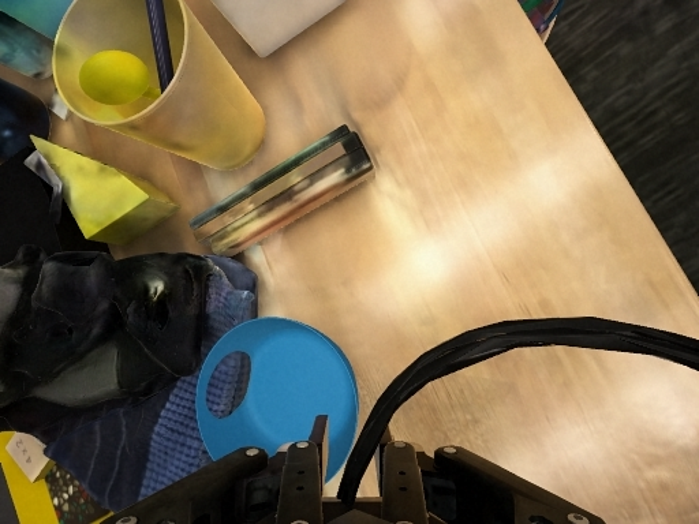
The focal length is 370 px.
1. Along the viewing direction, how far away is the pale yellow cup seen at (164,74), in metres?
0.224m
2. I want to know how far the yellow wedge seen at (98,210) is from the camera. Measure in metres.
0.310m
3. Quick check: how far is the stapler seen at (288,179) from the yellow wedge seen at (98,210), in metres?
0.169m
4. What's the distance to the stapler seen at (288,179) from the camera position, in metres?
0.282m
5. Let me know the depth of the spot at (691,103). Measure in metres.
1.117m
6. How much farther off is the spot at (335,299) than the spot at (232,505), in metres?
0.156m
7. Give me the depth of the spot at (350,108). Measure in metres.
0.301m
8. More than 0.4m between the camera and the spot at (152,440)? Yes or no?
no
